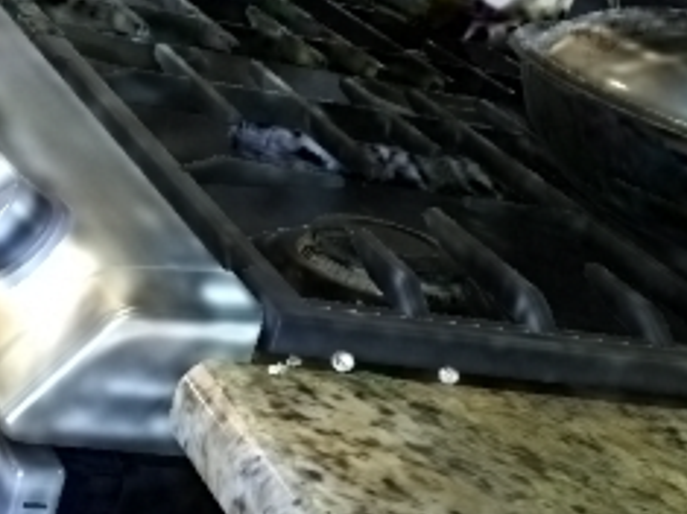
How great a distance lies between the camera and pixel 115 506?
2.055ft

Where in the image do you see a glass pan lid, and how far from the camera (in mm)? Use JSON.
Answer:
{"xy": [621, 51], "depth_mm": 828}

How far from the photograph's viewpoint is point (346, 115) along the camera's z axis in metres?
0.945

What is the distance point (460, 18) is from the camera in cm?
121.6

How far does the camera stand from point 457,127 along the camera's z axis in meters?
0.969

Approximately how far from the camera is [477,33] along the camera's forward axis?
1.221m

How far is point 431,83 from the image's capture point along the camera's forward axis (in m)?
1.094

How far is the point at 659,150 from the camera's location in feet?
2.577

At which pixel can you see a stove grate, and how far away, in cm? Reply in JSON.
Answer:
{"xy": [290, 313], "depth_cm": 62.9}
